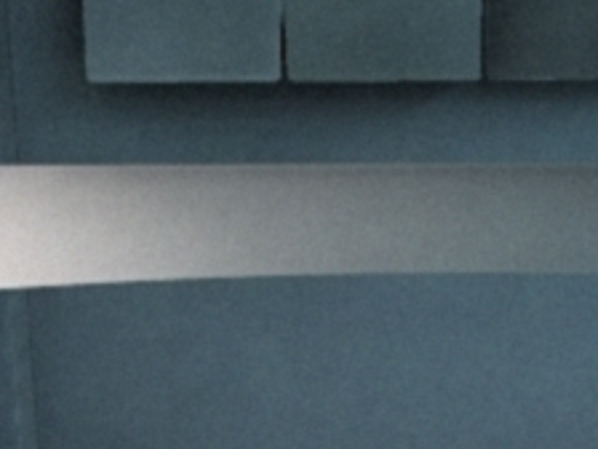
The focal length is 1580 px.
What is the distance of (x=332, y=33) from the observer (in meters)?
0.22

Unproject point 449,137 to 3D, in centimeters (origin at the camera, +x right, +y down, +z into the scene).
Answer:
(2.3, -1.3, 23.9)

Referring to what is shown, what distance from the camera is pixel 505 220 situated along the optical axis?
0.02 metres

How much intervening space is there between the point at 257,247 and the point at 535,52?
0.21 metres

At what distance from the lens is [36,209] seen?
0.073 feet

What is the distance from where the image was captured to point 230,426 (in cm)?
25.4

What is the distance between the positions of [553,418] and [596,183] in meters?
0.23

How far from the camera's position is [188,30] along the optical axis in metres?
0.23

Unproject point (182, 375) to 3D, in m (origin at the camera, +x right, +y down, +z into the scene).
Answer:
(-0.018, 0.024, 0.252)

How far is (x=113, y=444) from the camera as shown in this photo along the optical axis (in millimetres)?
256

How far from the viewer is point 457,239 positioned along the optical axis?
0.02 m

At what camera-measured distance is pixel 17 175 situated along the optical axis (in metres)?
0.03

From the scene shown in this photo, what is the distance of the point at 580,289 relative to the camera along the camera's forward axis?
24.3 centimetres

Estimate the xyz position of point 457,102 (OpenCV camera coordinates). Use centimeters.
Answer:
(2.4, -1.8, 23.7)
